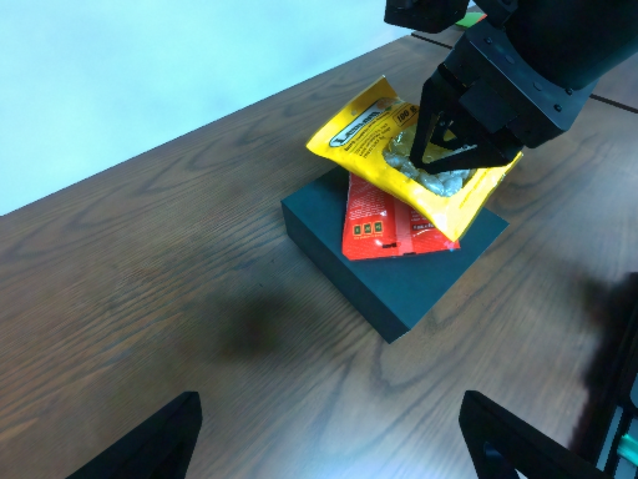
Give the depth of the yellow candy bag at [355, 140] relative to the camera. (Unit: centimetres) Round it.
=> 22
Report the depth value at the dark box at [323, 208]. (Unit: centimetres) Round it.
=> 29
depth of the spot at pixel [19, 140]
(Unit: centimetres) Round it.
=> 40
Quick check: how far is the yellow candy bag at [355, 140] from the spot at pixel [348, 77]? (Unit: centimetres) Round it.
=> 53
